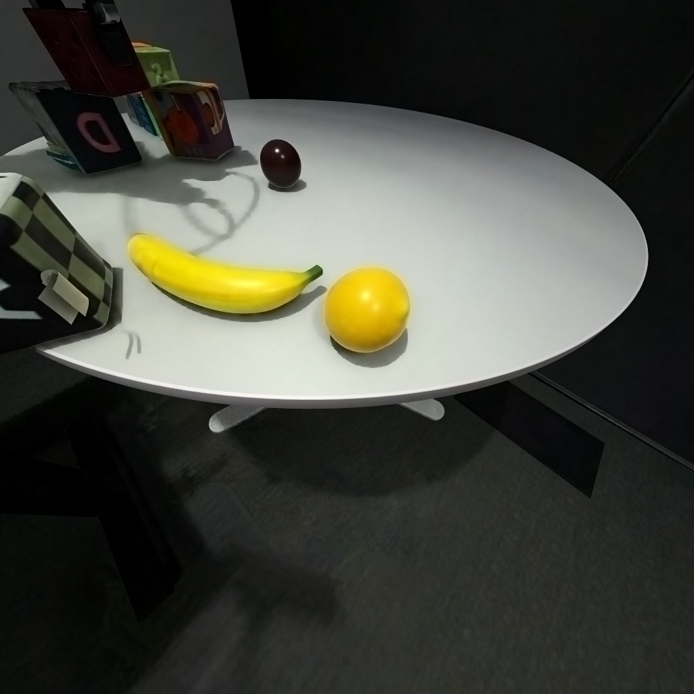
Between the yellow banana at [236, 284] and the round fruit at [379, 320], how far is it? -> ~107 millimeters
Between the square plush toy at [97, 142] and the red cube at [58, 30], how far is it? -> ~123 millimeters
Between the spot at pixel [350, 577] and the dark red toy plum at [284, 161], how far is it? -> ~927 millimeters
